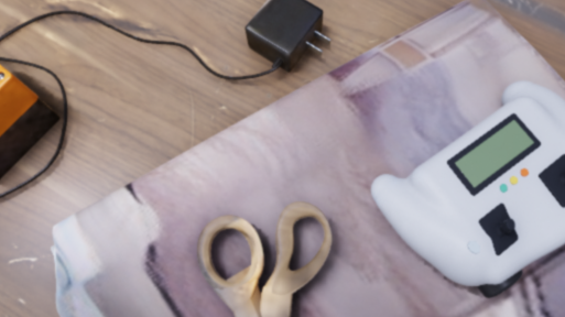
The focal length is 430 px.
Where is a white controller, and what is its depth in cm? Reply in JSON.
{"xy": [541, 188], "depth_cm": 26.8}
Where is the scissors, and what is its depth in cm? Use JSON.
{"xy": [253, 310], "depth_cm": 27.2}
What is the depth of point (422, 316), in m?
0.30
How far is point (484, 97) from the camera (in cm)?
32.7
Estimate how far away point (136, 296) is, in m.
0.29
